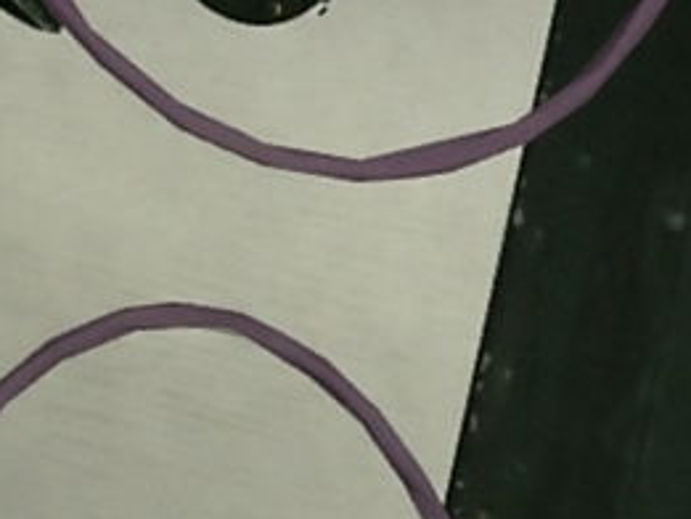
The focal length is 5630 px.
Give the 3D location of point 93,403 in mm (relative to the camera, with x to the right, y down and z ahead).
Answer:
(-91, 52, 2030)

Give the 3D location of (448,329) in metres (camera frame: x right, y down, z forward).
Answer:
(0.038, 0.026, 2.053)

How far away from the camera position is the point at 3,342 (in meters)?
2.030

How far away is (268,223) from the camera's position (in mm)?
2052

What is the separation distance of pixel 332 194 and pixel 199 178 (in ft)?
0.160

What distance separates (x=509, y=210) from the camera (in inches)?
81.49

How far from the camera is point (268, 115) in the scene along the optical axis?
206.0 cm

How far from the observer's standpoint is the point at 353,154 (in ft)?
6.763

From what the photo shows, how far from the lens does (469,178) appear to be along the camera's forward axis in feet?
6.776

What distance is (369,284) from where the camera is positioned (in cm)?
205.2

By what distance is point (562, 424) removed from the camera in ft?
6.733

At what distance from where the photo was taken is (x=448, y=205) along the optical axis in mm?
2062

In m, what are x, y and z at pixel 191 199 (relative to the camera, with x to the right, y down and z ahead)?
(-0.056, -0.022, 2.050)
